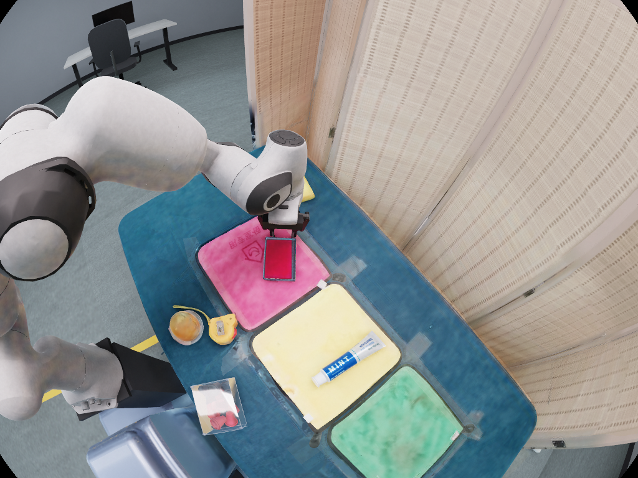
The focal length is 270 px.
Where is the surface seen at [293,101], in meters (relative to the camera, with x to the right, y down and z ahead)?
(-0.114, -0.620, 1.086)

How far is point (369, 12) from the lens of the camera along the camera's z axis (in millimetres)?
516

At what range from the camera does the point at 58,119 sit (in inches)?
5.72

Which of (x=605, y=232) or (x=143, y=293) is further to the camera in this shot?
(x=143, y=293)

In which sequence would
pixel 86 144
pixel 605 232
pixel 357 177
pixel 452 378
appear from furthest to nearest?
1. pixel 357 177
2. pixel 452 378
3. pixel 605 232
4. pixel 86 144

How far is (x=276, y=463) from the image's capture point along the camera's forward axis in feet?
1.45

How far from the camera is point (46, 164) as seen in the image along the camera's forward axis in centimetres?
11.8

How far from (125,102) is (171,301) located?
22.53 inches

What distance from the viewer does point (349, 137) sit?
88.0cm

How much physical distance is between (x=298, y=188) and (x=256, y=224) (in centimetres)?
26.1

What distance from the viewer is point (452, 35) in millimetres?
504

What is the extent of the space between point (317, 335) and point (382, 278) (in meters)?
0.25

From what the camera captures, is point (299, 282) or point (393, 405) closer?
point (393, 405)

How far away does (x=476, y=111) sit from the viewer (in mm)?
674

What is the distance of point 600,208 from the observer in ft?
1.25

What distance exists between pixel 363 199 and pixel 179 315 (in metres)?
0.86

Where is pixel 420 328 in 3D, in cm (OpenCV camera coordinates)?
(27.9, 24.8, 66.8)
